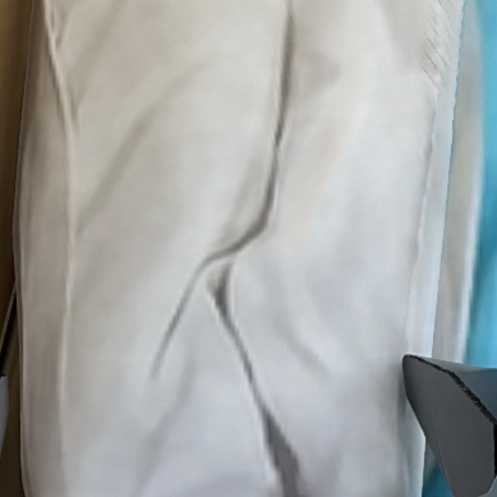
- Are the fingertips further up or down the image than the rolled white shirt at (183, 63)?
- Down
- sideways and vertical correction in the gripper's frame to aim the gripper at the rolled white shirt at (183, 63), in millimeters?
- 3 millimeters left / 61 millimeters up
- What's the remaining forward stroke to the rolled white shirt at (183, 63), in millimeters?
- 39 millimeters
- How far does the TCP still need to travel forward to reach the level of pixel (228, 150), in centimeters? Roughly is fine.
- 3 centimeters
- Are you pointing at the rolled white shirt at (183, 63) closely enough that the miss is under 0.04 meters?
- No
